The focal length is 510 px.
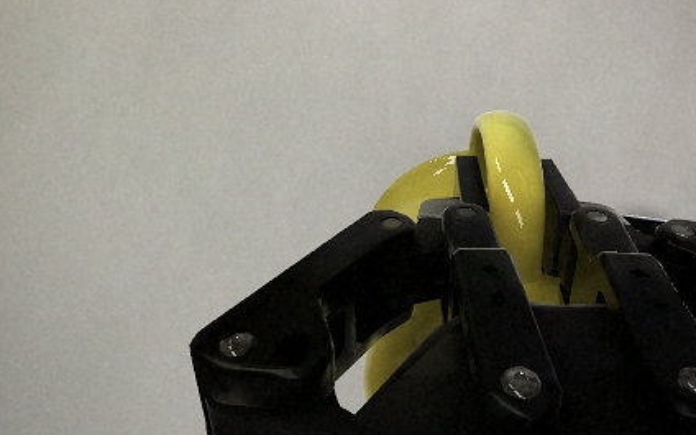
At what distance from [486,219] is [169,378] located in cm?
32.1

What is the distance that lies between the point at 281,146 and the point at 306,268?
0.269 meters

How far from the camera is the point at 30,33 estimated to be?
551 mm

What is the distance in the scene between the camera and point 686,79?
0.799ft

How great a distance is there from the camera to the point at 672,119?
9.64 inches

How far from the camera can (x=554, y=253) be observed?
0.137 metres

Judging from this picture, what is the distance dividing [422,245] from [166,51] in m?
0.392

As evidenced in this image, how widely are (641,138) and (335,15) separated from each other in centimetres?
22.2

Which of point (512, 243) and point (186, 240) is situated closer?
point (512, 243)

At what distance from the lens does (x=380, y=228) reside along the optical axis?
120mm

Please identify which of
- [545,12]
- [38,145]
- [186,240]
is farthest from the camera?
[38,145]

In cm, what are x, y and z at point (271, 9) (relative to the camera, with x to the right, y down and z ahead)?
(-5.8, -16.1, 39.4)

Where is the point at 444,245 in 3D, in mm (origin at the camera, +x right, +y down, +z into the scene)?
(23, 7, 123)

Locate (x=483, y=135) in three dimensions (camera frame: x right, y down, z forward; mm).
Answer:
(41, -24, 149)

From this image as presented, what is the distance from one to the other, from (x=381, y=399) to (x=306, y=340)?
0.017 meters

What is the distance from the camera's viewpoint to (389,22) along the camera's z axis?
0.339 metres

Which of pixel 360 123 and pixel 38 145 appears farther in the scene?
pixel 38 145

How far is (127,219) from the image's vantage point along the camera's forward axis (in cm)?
43.1

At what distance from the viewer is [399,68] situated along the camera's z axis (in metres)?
0.330

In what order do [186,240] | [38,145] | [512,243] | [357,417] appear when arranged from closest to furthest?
[357,417]
[512,243]
[186,240]
[38,145]

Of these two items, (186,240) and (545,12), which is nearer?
(545,12)

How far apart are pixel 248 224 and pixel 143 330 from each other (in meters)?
0.114

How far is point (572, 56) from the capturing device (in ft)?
0.901
